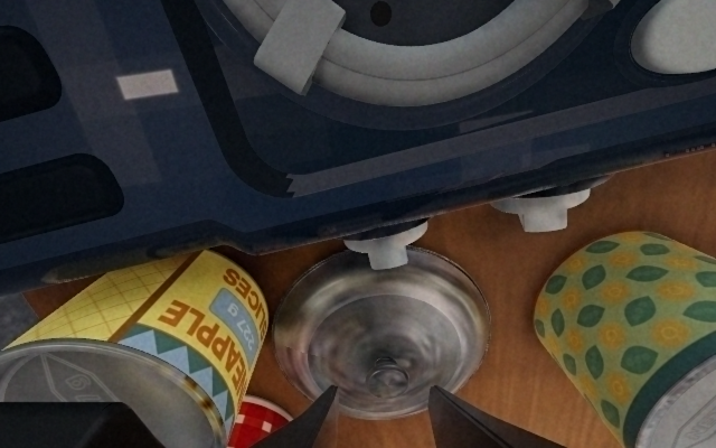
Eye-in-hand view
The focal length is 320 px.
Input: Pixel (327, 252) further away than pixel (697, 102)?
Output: yes
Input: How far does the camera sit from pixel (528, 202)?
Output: I'd estimate 8.7 cm.
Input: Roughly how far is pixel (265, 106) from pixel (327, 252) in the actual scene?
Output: Around 6.8 cm.
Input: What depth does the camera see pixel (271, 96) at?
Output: Maybe 6.4 cm.
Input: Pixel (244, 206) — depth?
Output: It's about 7.1 cm away.
